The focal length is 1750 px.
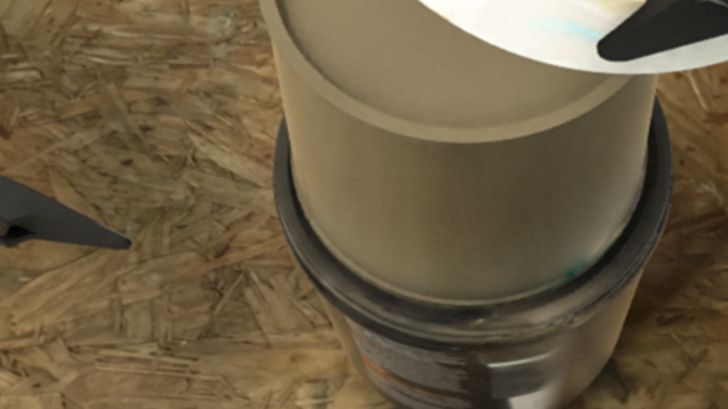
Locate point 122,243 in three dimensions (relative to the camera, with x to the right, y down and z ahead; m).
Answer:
(-0.072, 0.012, 0.524)

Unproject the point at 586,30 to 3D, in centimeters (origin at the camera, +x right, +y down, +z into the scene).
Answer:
(4.2, -3.2, 32.6)

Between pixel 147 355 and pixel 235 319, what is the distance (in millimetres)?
32

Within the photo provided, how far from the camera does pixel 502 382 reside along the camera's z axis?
0.531m

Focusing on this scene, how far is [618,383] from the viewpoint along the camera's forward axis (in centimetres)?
58.3

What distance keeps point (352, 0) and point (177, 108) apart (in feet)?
0.735

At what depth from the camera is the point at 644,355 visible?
0.588 meters

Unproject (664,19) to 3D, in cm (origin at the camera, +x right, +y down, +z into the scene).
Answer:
(5.4, -3.3, 31.5)

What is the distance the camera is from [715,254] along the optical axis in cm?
60.5

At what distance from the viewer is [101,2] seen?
0.678 metres

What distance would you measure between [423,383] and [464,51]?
0.477 feet

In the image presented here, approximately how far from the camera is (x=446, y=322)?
1.618 feet

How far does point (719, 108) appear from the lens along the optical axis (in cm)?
63.4

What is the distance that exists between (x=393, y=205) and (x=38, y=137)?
23.6 centimetres

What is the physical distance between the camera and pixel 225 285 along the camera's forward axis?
613 millimetres

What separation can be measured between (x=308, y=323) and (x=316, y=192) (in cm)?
12.6

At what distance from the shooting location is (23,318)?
2.008ft
